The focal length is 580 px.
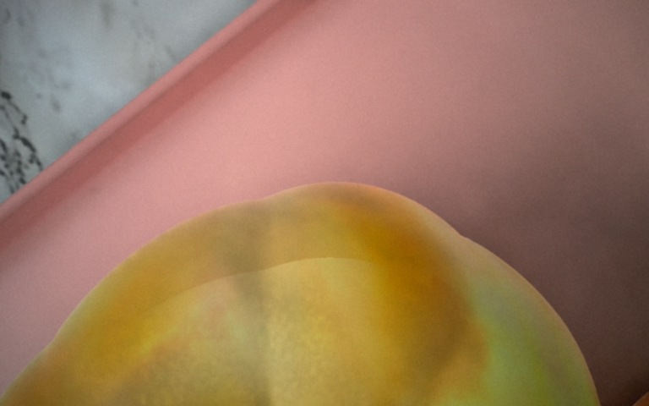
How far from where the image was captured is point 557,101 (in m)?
0.141

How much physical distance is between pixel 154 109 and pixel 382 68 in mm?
55

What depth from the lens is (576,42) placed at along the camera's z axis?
0.141 meters

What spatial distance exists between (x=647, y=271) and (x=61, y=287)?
142 mm

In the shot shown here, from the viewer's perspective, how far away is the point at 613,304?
0.140 m

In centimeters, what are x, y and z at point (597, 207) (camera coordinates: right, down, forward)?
(6.6, 0.1, 14.0)

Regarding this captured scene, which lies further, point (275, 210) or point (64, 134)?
point (64, 134)

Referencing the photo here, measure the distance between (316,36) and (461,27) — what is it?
0.116ft

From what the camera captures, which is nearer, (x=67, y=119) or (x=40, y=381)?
(x=40, y=381)

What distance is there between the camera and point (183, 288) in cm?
6.2

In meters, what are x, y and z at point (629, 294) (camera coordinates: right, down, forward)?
(0.074, 0.022, 0.140)

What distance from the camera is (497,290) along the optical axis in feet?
0.242

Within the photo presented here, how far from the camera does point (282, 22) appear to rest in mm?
136

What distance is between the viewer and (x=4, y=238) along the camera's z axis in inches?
5.29

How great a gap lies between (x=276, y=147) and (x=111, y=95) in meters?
0.044

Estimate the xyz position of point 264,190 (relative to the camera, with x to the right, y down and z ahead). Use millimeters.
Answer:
(-15, -3, 141)

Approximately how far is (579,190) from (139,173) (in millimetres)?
107

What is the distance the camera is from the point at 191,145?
14.1 cm

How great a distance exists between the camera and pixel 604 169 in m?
0.141

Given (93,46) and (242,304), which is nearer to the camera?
(242,304)

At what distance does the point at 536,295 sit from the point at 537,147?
0.068 metres
